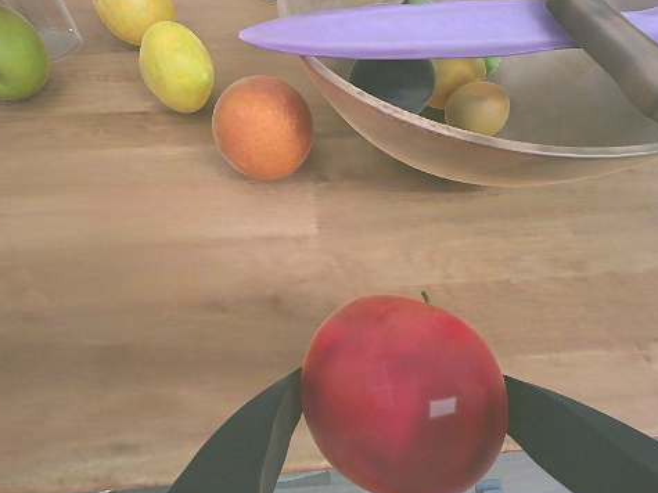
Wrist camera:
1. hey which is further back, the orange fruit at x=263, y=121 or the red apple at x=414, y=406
the orange fruit
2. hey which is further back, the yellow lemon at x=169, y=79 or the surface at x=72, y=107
the surface at x=72, y=107
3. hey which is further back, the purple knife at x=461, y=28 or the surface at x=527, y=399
the purple knife at x=461, y=28
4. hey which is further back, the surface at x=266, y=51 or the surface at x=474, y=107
the surface at x=266, y=51
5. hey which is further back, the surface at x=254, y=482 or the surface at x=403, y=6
the surface at x=403, y=6
